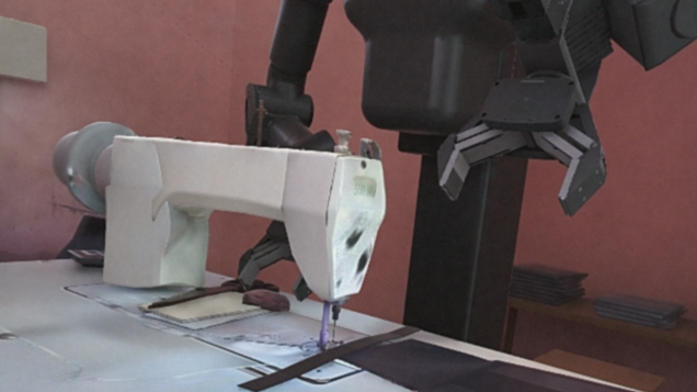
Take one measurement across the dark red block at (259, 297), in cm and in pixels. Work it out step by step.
Real size ≈ 6.5 cm
Edges: (243, 294), (290, 305)
Apparent size = √((290 - 243)² + (305 - 294)²) = 48 px
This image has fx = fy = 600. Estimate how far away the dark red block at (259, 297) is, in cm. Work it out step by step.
Depth = focal length × real size / apparent size = 600 × 6.5 / 48 = 81.2 cm
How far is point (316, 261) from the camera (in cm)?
64.8
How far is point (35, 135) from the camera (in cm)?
135.0
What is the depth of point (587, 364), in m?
1.699
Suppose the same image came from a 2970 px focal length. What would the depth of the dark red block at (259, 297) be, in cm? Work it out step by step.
Depth = focal length × real size / apparent size = 2970 × 6.5 / 48 = 402.2 cm
